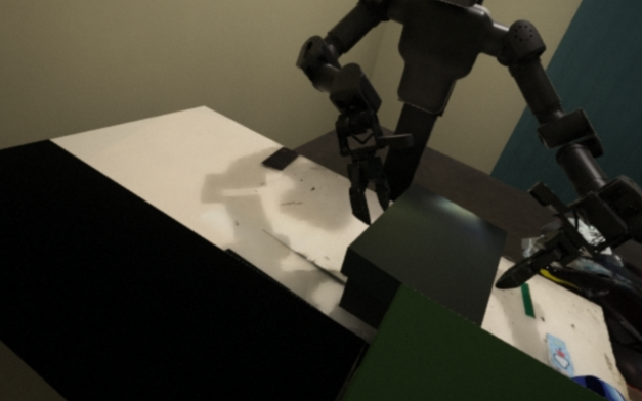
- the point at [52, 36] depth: 1225 mm.
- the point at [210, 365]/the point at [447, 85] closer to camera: The point at [210, 365].
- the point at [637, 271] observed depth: 1048 mm.
